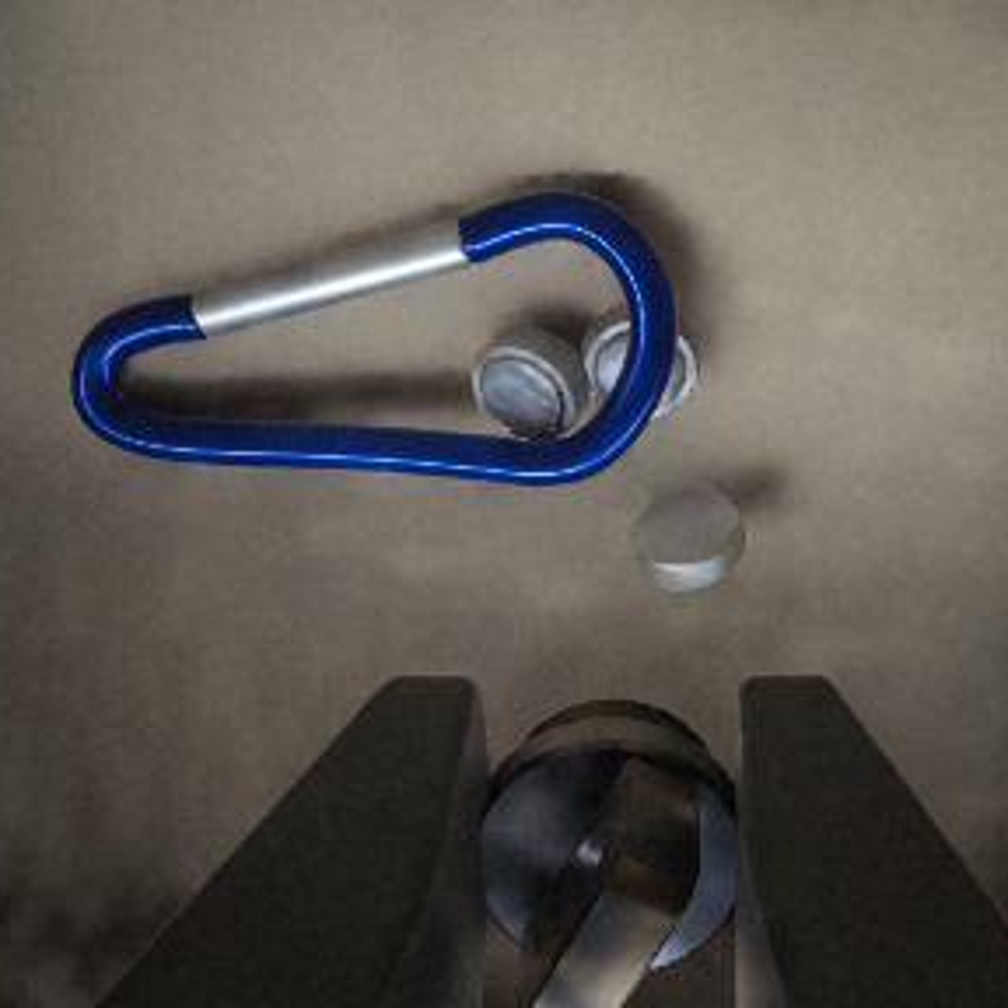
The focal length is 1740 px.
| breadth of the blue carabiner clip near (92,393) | 0.7 inches |
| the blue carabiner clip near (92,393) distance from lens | 5.1 inches |
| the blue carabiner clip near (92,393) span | 1.7 inches |
